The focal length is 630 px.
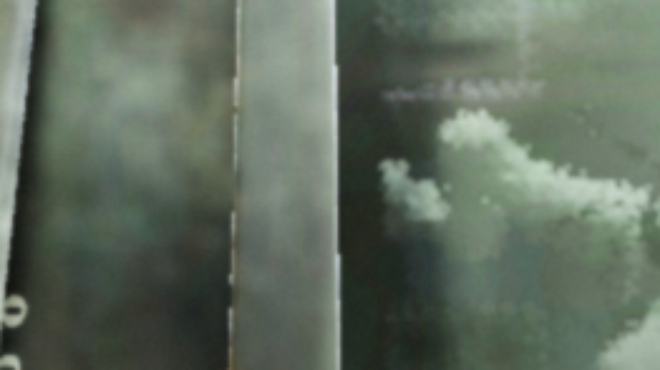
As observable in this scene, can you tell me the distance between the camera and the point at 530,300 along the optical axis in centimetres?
28.5

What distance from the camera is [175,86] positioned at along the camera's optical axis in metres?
0.197

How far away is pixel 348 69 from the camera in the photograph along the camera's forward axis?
338 millimetres

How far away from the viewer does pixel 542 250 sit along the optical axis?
0.293 meters

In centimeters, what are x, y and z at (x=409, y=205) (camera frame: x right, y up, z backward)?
(3.8, -1.1, -30.8)

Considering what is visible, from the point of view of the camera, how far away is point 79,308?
17.2 cm

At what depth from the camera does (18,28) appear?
19.0 cm

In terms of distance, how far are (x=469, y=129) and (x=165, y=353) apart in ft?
0.660

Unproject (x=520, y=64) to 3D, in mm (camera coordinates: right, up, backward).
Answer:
(95, 58, -327)

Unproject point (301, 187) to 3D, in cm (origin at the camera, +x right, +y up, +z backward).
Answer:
(-0.6, -0.1, -13.5)

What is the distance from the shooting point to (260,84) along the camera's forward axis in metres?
0.142

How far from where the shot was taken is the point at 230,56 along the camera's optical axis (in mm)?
202

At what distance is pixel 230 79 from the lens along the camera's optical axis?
0.199m
